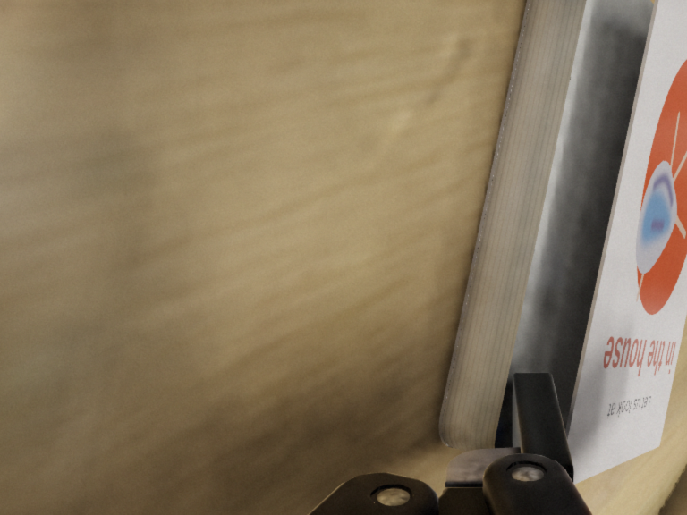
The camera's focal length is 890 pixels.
**Question:** How far ahead of the fingertips, along the approach axis, is the point at (680, 14)? Use centimeters. Reply in plain English.
**Answer:** Along the gripper's pointing direction, the point at (680, 14) lies ahead of the fingertips by 2.8 cm.

**Question:** Please state the horizontal and vertical adjustment that aligns the gripper's axis with the point at (680, 14). Use centimeters. Reply in plain English.
**Answer:** Pointing the fingers straight at the point at (680, 14) calls for a shift of 0.8 cm right and 7.4 cm up.

**Question:** What's the forward offset of the point at (611, 400) from the fingertips along the tool axis? Use centimeters. Reply in plain English.
**Answer:** In the gripper's forward direction, the gap from the tips to the point at (611, 400) measures 1.3 cm.

**Question:** How far do I shift left or right to line up with the point at (611, 400)? Use centimeters. Reply in plain English.
**Answer:** To line the gripper up with the point at (611, 400), it needs to move 0.4 cm left.

